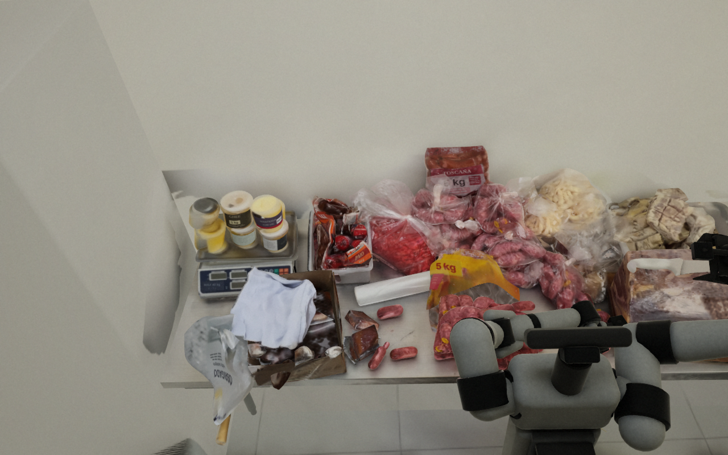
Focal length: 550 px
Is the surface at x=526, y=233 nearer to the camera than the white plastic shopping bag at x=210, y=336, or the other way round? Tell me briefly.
The white plastic shopping bag at x=210, y=336 is the nearer one.
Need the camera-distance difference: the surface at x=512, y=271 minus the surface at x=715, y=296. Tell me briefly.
The gap is 32 centimeters.
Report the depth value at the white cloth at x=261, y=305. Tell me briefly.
The camera is 163 centimeters from the white cloth at x=261, y=305.
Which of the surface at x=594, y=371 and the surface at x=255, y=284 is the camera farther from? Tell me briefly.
The surface at x=255, y=284 is further.
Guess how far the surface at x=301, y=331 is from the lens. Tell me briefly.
Somewhere near 159 centimeters.
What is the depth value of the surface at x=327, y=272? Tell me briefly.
Somewhere near 170 centimeters.
